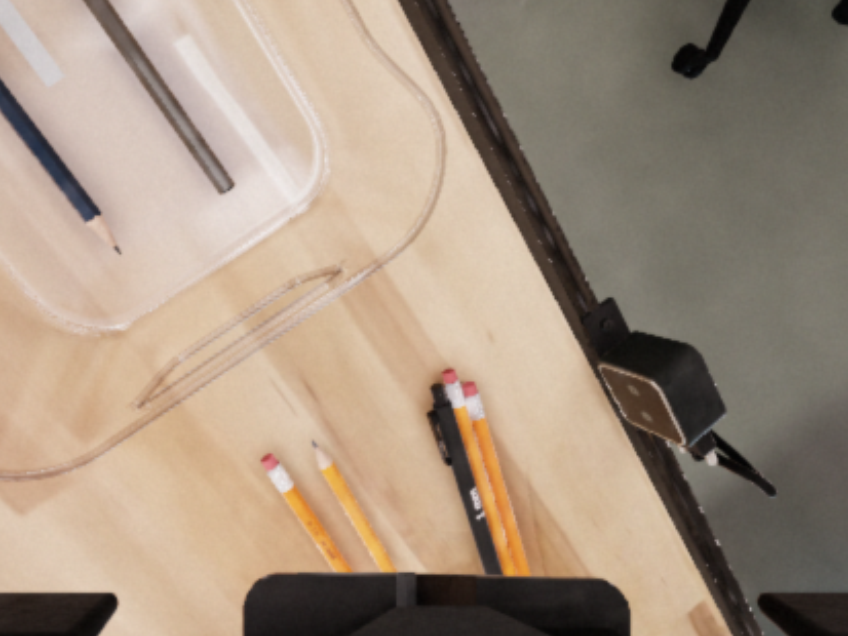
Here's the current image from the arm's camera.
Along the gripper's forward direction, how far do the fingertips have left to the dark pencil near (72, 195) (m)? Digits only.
0.057
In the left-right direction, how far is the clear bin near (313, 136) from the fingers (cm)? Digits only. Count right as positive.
-3.7
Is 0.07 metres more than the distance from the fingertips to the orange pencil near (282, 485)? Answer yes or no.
No
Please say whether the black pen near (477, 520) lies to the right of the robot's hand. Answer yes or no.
Yes
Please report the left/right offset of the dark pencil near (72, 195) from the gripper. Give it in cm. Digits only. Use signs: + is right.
-13.0
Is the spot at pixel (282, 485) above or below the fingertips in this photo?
Above
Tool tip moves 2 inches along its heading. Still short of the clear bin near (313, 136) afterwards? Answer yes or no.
Yes
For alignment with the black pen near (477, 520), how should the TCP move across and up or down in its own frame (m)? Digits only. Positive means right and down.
0.044, 0.023
